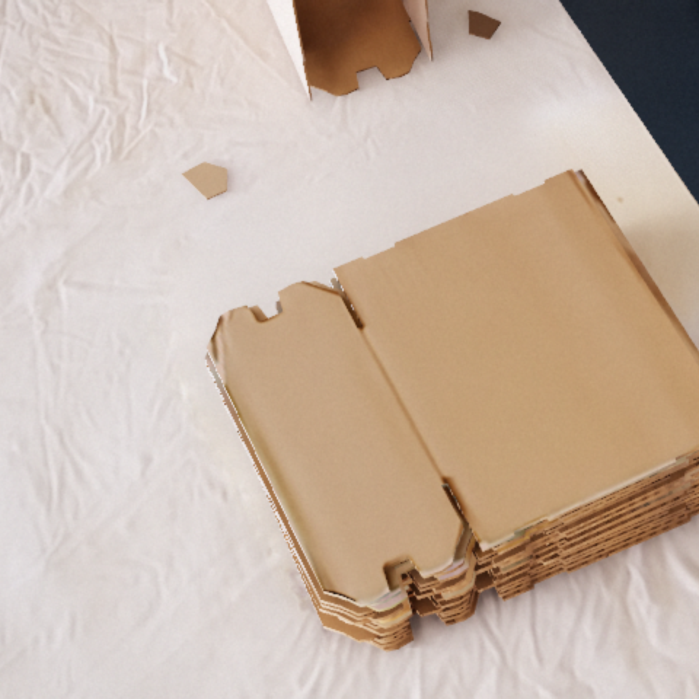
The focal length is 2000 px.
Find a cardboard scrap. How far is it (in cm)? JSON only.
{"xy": [207, 179], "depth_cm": 151.5}
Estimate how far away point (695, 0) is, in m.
2.177
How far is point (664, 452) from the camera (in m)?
1.286
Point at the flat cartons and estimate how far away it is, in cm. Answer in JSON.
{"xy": [571, 341], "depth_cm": 133.4}
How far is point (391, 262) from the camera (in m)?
1.377
